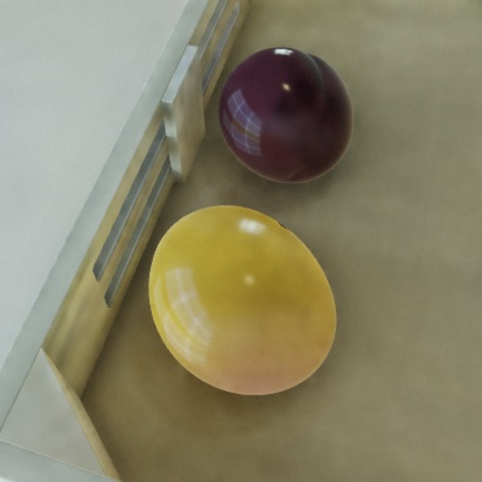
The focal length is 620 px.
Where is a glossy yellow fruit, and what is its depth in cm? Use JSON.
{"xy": [249, 277], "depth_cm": 17.7}
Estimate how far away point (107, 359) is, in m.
0.23
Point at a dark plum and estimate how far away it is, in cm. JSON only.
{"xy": [280, 87], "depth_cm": 22.3}
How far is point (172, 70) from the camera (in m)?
0.23
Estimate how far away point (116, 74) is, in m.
0.31
